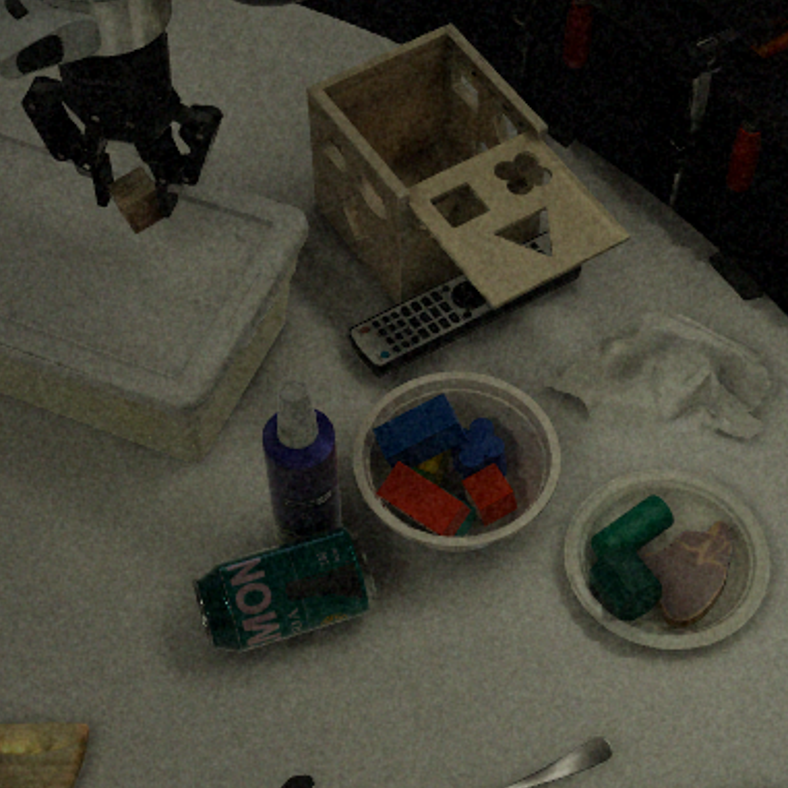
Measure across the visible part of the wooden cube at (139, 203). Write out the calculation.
Physical size ≈ 4.1 cm
Edge pixels: (124, 175), (152, 225)
Size in pixels = √((152 − 124)² + (225 − 175)²) = 57 px
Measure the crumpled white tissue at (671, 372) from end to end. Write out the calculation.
Physical size ≈ 15.5 cm
Edge pixels: (577, 361), (771, 385)
Size in pixels = √((771 − 577)² + (385 − 361)²) = 195 px
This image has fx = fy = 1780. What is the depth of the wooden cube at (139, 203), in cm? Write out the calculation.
Depth = focal length × physical size / size in pixels = 1780 × 4.1 / 57 = 128.0 cm
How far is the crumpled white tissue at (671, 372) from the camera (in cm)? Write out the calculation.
Depth = focal length × physical size / size in pixels = 1780 × 15.5 / 195 = 141.5 cm
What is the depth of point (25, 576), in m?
1.319
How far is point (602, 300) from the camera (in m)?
1.489
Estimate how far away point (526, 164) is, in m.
1.431
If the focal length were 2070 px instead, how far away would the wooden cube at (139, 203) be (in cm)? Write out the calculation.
Depth = focal length × physical size / size in pixels = 2070 × 4.1 / 57 = 148.9 cm
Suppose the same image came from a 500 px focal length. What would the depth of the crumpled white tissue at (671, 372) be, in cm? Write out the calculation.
Depth = focal length × physical size / size in pixels = 500 × 15.5 / 195 = 39.7 cm
